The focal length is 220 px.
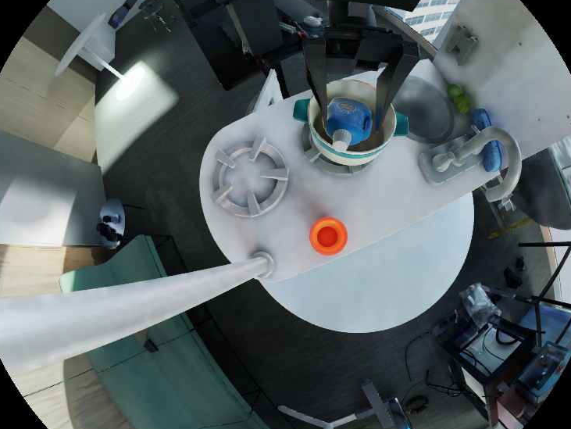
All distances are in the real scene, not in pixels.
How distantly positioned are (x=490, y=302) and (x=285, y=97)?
2056 millimetres

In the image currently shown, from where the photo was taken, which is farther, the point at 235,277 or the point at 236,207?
the point at 236,207

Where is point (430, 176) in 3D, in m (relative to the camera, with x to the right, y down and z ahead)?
(0.240, -0.063, 0.305)

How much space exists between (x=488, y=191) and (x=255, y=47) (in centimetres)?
88.0

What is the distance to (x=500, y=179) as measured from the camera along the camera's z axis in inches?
39.86

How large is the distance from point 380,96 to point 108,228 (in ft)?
6.646

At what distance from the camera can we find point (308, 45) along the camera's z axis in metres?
0.159

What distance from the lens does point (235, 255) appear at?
358 mm

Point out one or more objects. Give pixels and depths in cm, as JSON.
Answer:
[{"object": "dark grey chair", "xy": [528, 195], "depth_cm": 72.3}, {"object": "orange cup", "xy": [321, 238], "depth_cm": 33.7}]

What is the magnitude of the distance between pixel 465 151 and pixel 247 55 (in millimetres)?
884

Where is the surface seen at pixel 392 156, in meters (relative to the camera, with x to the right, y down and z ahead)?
(0.182, -0.098, 0.335)

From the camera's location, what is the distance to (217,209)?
14.68 inches

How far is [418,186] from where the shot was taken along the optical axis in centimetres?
32.2

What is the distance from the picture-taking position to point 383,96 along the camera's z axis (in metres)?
0.219

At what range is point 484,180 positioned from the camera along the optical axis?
0.978 ft

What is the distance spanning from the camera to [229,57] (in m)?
0.782

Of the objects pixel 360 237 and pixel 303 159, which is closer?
pixel 360 237

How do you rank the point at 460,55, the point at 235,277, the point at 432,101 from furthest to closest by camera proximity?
the point at 432,101 > the point at 460,55 > the point at 235,277
